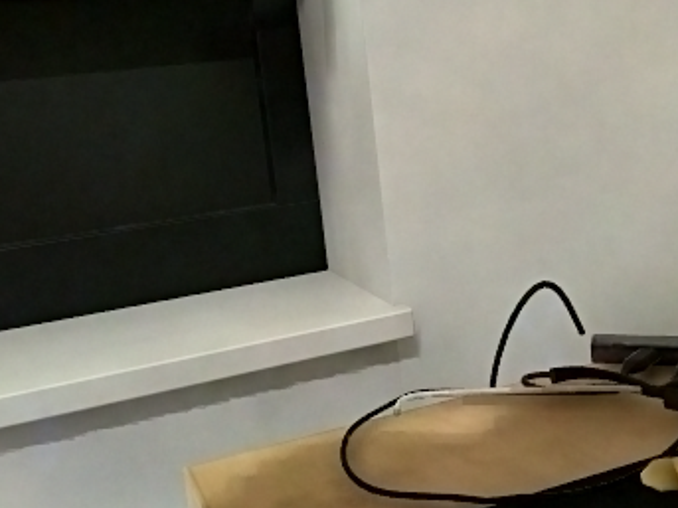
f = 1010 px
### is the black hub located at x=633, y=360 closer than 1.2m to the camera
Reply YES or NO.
YES

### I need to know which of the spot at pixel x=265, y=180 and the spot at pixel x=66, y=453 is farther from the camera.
the spot at pixel x=265, y=180

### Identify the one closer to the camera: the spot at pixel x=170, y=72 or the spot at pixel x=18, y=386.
the spot at pixel x=18, y=386

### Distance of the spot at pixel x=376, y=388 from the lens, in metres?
0.711m

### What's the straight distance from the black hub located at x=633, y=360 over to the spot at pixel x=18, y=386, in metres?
0.362m

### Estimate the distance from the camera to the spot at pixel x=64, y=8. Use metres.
0.767m

